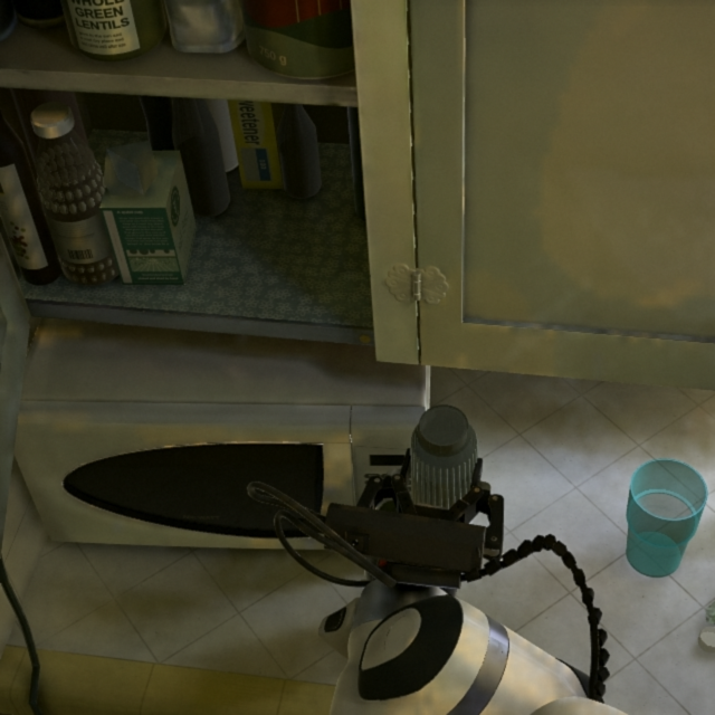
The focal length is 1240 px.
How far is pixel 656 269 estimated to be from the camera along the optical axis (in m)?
1.116

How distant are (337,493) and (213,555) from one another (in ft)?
0.747

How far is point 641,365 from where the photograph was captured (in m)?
1.203

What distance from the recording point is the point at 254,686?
140.0 centimetres

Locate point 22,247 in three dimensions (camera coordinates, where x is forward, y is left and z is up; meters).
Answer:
(1.289, 0.349, 0.115)

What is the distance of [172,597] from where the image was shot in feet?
4.865

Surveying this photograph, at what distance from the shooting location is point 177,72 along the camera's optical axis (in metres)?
1.071

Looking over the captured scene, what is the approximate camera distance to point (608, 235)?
3.593ft

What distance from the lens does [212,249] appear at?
1357 millimetres

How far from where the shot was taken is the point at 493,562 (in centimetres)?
101.4

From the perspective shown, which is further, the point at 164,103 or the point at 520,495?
the point at 520,495

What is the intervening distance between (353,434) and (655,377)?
1.054 feet

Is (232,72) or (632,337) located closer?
(232,72)

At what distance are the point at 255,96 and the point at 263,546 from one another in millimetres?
624

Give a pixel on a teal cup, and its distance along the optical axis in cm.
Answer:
(673,511), 147.0 cm

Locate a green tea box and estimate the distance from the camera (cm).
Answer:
(135, 234), 127.1 cm

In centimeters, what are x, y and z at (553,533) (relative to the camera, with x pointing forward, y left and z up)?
(151.7, -24.0, -21.6)

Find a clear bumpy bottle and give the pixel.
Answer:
(85, 251)

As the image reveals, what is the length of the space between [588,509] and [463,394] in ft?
0.789

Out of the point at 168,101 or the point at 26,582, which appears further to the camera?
the point at 26,582
